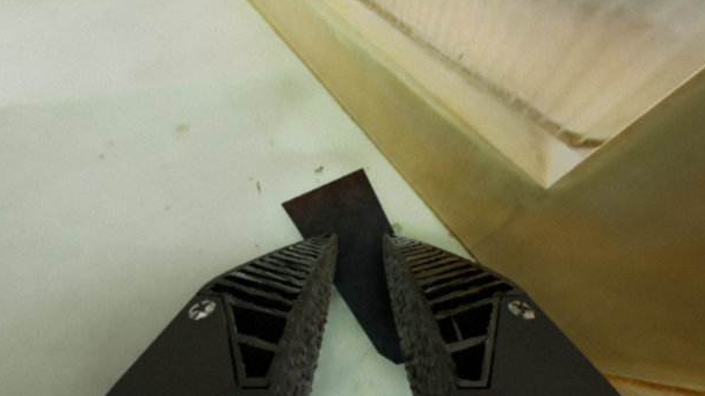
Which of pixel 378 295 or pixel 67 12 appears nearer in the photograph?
pixel 378 295

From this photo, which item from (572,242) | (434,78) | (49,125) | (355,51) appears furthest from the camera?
(49,125)

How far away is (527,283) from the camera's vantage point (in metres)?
0.083

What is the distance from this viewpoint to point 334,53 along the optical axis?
138 millimetres

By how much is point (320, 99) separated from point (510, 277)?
150 millimetres

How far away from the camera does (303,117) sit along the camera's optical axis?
153mm

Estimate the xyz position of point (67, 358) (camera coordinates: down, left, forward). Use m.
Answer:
(0.060, 0.106, 0.090)

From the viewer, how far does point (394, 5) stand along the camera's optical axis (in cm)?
10.4

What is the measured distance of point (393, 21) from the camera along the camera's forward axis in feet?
0.358

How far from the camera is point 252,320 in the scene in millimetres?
52

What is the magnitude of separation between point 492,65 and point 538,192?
46mm

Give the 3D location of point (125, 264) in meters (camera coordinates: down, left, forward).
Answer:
(0.030, 0.102, 0.107)

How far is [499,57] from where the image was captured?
74mm

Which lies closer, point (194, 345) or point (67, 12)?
point (194, 345)

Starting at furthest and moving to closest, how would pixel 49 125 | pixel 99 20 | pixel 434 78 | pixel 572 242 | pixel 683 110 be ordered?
pixel 99 20
pixel 49 125
pixel 434 78
pixel 572 242
pixel 683 110

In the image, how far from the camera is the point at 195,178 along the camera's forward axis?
0.130m

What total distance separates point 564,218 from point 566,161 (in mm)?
18

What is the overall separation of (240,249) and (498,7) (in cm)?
13.3

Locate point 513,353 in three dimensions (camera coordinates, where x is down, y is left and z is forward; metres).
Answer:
(0.027, -0.028, 0.040)

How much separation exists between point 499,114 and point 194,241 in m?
0.138

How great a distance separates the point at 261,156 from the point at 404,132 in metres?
0.083

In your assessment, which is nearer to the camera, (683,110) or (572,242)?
(683,110)

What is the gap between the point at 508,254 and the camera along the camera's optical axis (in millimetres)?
84
